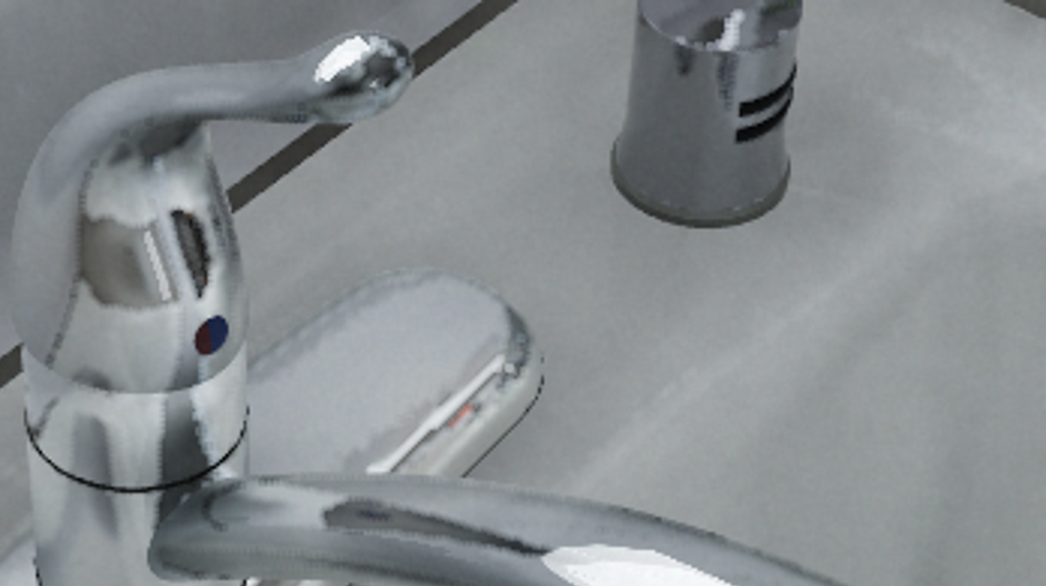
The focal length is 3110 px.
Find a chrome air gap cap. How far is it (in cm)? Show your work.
Position in the image: (734, 118)
Edges: (625, 105), (786, 117)
Apparent size = sqrt((786 - 625)^2 + (117 - 105)^2) = 161 px
Real size ≈ 3.9 cm
Depth = focal length * real size / apparent size = 3110 * 3.9 / 161 = 75.3 cm
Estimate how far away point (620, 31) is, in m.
0.812
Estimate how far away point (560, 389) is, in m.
0.719
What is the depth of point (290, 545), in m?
0.569
